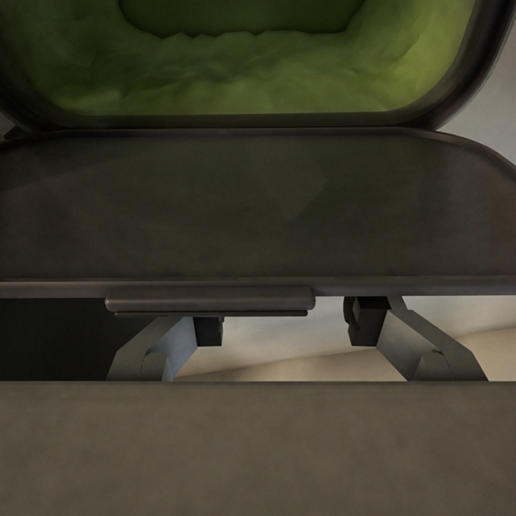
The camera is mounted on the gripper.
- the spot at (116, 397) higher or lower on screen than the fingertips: lower
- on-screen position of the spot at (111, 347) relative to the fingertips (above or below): below
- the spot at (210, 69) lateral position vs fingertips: 0.04 m left
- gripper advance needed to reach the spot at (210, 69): 0.19 m
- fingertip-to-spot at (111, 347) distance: 0.19 m
